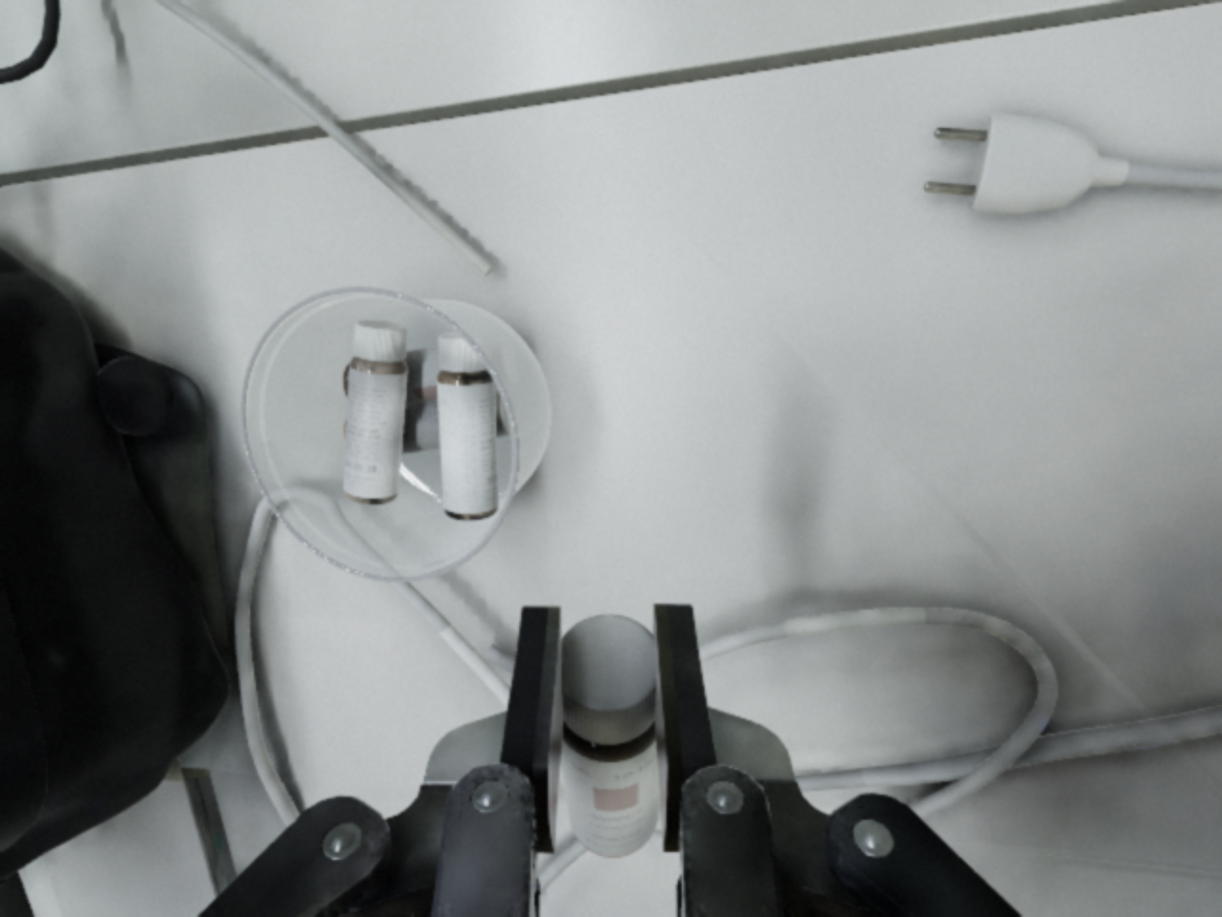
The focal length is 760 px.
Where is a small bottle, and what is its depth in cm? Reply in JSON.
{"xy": [468, 478], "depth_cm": 31.7}
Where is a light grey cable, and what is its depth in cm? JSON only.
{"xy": [1047, 157], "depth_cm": 27.1}
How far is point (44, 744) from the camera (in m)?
0.34
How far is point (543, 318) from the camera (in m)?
0.34
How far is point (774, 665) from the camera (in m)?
0.36
